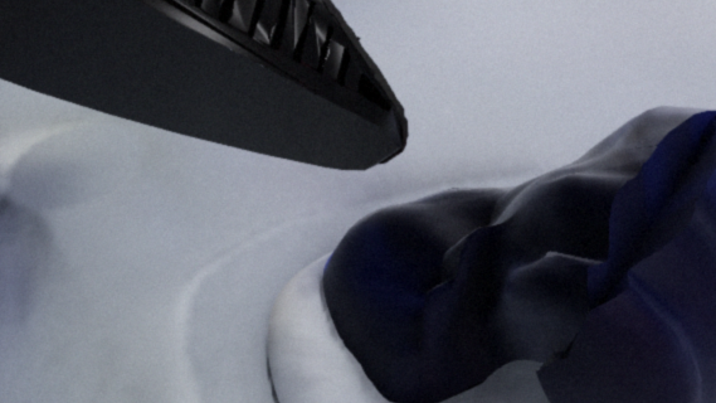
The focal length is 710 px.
The actual distance between the spot at (490, 48) and the spot at (164, 363) is close to 163mm.
The actual distance between the spot at (646, 100) and the spot at (34, 161) is close to 199mm.
The actual distance between the spot at (613, 9) and the spot at (608, 334) is close to 208mm.
In this image, the spot at (613, 9) is behind the spot at (608, 334) by roughly 176mm.
The spot at (34, 161) is at a depth of 233mm.
The distance between the lens and the spot at (646, 100) is 226mm.
The estimated depth of the spot at (490, 48) from the camera is 259mm.
